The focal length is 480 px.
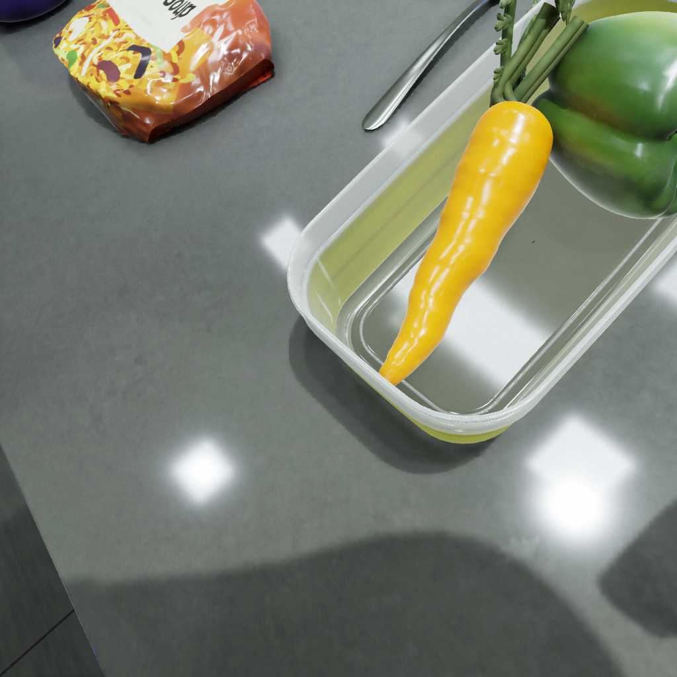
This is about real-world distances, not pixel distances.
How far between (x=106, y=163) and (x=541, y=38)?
0.288 m

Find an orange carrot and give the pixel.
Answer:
[496, 197]

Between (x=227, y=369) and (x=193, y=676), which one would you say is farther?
(x=227, y=369)

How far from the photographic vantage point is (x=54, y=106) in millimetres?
384

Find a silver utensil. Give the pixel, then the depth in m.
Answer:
(397, 93), 0.302 m

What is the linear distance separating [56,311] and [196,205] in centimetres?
10.8

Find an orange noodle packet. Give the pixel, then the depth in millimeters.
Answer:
[159, 69], 322 millimeters

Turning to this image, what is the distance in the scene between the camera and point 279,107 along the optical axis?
12.93 inches

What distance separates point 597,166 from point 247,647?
0.819 ft

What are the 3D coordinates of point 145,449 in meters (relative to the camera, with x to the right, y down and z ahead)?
(-0.099, 0.057, 0.245)

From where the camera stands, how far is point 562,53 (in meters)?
0.212

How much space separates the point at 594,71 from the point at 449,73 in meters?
0.131

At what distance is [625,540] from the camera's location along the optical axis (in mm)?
187

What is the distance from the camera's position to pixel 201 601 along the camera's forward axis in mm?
210

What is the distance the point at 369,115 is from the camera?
30.4 centimetres

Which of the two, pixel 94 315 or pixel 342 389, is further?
pixel 94 315

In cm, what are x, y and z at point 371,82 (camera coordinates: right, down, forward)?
(2.2, -17.1, 31.9)

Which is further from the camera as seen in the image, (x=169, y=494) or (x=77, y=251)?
(x=77, y=251)

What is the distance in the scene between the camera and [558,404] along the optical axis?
21.2cm

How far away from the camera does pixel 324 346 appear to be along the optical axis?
0.248m
